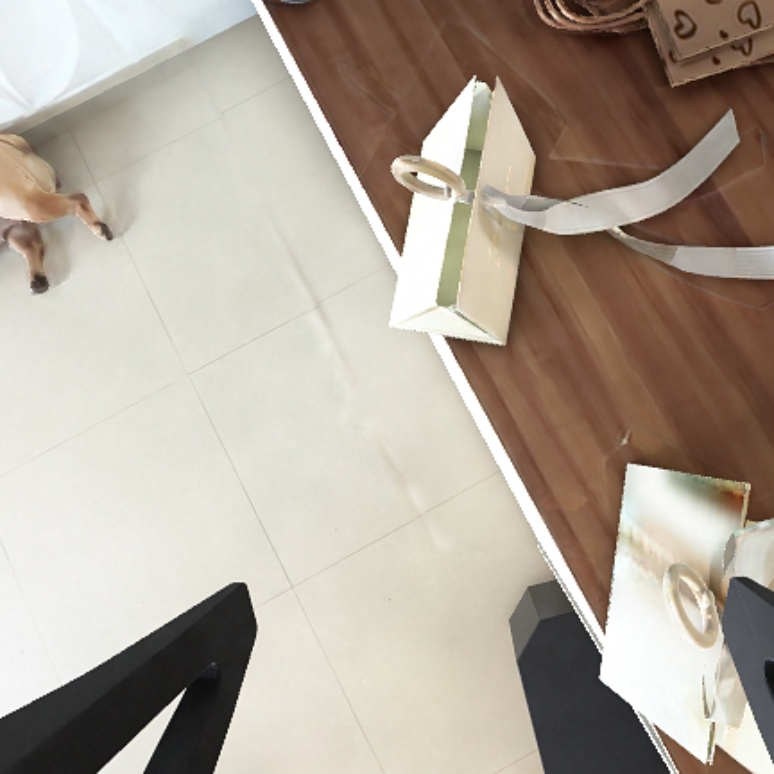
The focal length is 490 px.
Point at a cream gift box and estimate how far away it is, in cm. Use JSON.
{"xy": [438, 264], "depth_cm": 25.2}
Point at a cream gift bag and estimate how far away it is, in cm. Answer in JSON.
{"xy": [690, 550], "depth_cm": 25.0}
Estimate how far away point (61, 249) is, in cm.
127.5
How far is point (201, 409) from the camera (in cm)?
122.0
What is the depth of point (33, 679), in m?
1.165
